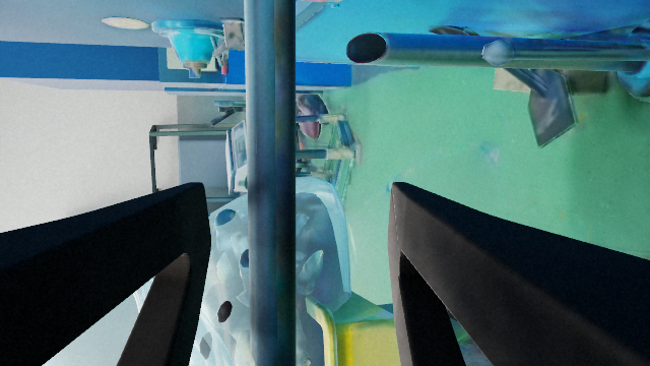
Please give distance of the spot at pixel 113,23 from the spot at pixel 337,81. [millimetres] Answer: I get 1141mm.
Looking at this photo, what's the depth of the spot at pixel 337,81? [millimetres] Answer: Roughly 1945mm.
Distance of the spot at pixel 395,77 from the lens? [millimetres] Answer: I'd estimate 1550mm.
